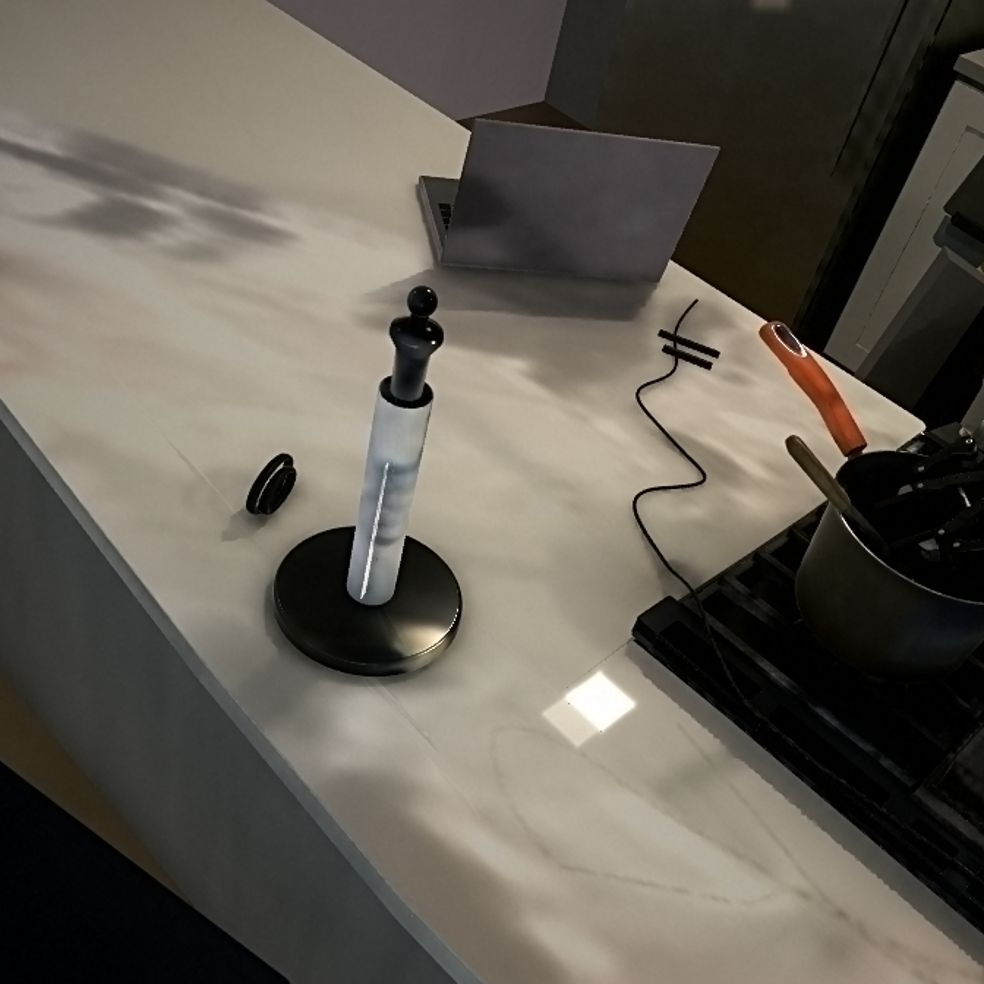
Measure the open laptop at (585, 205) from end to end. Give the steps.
Real size ≈ 37.4 cm
Endpoints: (419, 186), (689, 218)
Size in pixels = √((689 - 419)² + (218 - 186)²) = 272 px
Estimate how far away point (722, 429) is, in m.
1.301
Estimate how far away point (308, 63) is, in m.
1.778
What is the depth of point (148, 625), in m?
1.394
